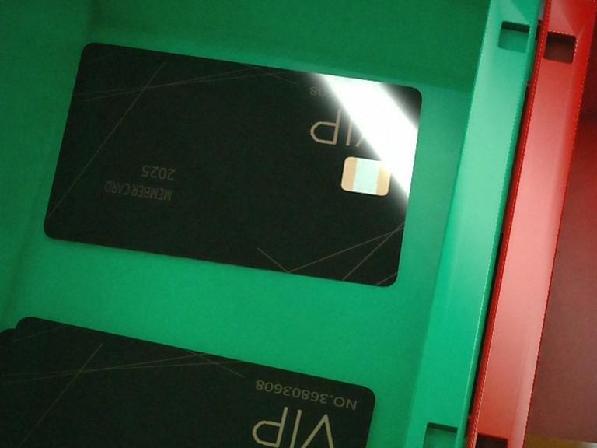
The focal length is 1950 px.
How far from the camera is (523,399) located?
0.37 meters

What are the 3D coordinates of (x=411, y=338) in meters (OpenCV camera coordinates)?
(0.027, 0.027, 0.457)

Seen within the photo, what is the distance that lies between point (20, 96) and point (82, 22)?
0.05m

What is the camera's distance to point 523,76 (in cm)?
39.9

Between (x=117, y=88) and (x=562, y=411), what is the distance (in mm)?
134

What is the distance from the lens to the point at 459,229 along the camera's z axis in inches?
15.17

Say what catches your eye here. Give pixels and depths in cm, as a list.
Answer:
- black credit card (277,197): 47.1 cm

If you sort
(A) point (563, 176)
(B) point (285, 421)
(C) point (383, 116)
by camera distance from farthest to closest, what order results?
(C) point (383, 116)
(B) point (285, 421)
(A) point (563, 176)

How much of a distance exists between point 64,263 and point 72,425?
0.136 feet

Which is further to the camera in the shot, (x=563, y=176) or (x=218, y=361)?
(x=218, y=361)

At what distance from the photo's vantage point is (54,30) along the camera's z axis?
0.46 meters

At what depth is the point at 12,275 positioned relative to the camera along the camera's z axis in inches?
18.08

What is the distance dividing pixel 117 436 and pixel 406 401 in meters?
0.07

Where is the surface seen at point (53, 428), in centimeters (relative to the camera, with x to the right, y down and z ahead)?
(-5.6, 4.7, 44.5)

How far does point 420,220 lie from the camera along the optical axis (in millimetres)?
470

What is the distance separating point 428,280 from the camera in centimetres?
46.3

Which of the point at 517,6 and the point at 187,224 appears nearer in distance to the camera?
the point at 517,6

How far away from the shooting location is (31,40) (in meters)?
0.44
